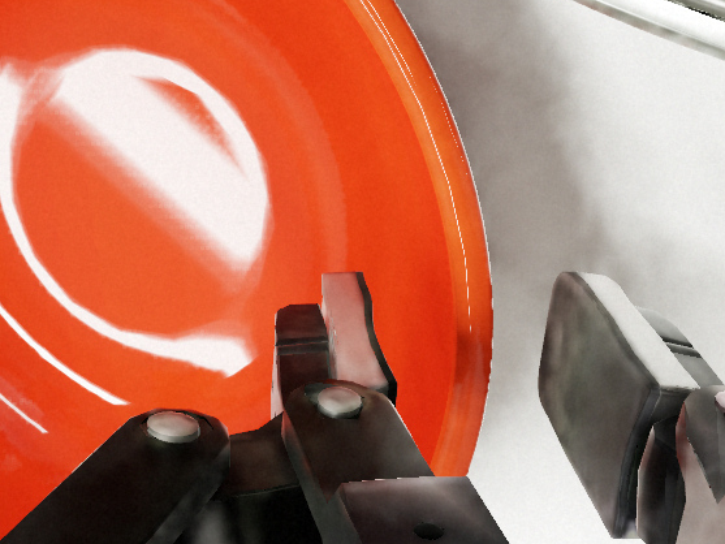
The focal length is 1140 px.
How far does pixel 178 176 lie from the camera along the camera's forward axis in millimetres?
225

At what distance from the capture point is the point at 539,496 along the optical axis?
230 millimetres

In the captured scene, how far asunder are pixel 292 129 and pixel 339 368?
0.285ft

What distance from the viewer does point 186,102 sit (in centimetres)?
21.9

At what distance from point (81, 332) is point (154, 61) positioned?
0.205 ft

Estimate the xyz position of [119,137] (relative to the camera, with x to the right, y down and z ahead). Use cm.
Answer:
(-4.8, -2.7, 22.6)

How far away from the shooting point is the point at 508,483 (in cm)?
23.1

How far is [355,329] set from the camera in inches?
5.71

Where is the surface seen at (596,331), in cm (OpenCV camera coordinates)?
(3.0, 0.8, 15.5)

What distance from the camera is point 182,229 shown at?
22.9cm

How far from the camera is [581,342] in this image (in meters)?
0.160

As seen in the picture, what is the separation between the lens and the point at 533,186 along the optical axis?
21.0 centimetres

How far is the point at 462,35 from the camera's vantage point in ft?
0.670

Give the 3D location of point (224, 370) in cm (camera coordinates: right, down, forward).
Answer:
(-2.9, 2.0, 23.6)
